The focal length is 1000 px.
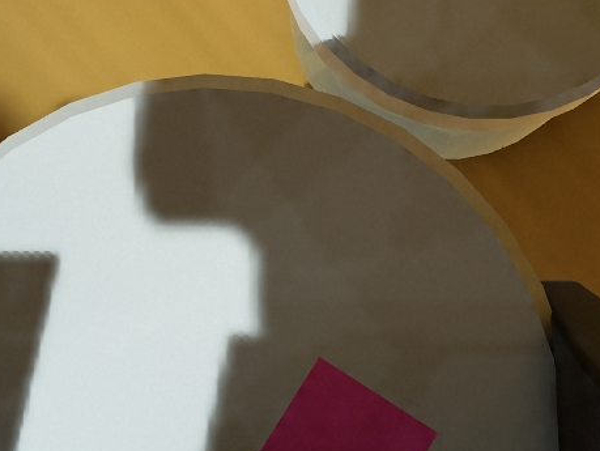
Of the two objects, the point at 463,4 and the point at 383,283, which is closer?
the point at 383,283

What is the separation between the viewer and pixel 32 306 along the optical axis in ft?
0.261

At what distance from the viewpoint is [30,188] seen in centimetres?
8.0

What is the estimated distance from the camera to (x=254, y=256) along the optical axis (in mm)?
80

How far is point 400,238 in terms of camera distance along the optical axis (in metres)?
0.080

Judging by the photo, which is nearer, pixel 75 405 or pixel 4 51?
pixel 75 405

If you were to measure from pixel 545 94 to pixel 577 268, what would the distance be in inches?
1.91

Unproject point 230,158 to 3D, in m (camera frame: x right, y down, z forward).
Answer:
(-0.006, -0.005, 0.081)

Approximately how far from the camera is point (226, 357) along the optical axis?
7.9 cm

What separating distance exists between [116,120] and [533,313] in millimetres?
37

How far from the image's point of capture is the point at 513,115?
138 mm

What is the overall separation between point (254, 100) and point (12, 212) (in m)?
0.022

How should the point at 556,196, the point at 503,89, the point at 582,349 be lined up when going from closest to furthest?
the point at 582,349
the point at 503,89
the point at 556,196

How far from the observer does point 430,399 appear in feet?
0.261

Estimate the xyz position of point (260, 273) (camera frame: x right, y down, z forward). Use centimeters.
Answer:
(-0.3, 0.4, 8.0)

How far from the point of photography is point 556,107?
0.138 metres

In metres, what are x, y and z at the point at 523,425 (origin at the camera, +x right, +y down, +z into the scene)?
(0.018, 0.016, 0.079)

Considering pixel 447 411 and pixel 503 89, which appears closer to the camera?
pixel 447 411

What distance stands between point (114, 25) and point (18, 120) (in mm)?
24

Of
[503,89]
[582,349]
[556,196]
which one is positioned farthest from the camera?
[556,196]

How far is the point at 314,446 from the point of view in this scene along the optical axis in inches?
3.10
